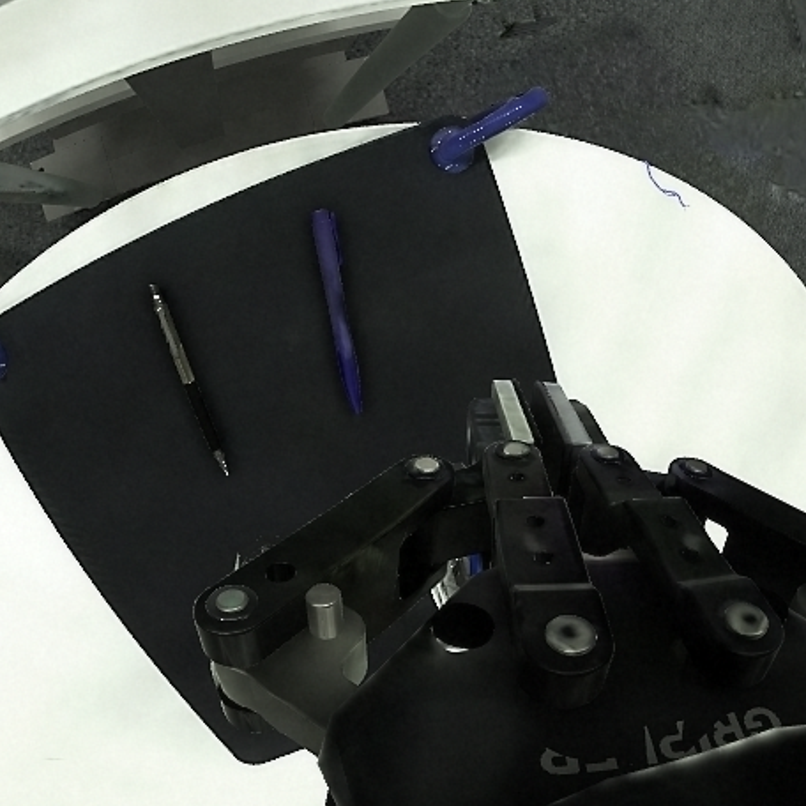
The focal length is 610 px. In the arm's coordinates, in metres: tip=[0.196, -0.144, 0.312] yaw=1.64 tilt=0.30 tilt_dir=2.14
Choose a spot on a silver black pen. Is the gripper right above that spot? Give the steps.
Silver black pen: at (190, 384)
Going straight down, the gripper lands at: (364, 301)
Gap right in the image ≈ -0.111 m
Gap up in the image ≈ -0.045 m
Image right, in the arm's axes = (cos(yaw), sin(yaw)) = (cos(1.64), sin(1.64)) = (-0.069, 0.998)
Image up, in the arm's axes = (-sin(yaw), cos(yaw)) = (-0.998, -0.069)
Move = gap right · image right + gap up · image up = -0.111 · (-0.069, 0.998) + (-0.045) · (-0.998, -0.069) = (0.053, -0.108) m
Target = tip + move = (0.196, -0.144) + (0.053, -0.108) = (0.249, -0.252) m
Length of the move = √(0.053² + (-0.108)²) = 0.120 m
Lined up (within 0.02 m)? 0.120 ≥ 0.02, so no
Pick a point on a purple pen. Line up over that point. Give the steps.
Purple pen: at (327, 248)
Going straight down, the gripper lands at: (364, 301)
Gap right in the image ≈ -0.025 m
Gap up in the image ≈ 0.035 m
Image right, in the arm's axes = (cos(yaw), sin(yaw)) = (cos(1.64), sin(1.64)) = (-0.069, 0.998)
Image up, in the arm's axes = (-sin(yaw), cos(yaw)) = (-0.998, -0.069)
Move = gap right · image right + gap up · image up = -0.025 · (-0.069, 0.998) + 0.035 · (-0.998, -0.069) = (-0.033, -0.027) m
Target = tip + move = (0.196, -0.144) + (-0.033, -0.027) = (0.163, -0.171) m
Length of the move = √((-0.033)² + (-0.027)²) = 0.043 m
Lined up to begin with (within 0.02 m)? 0.043 ≥ 0.02, so no
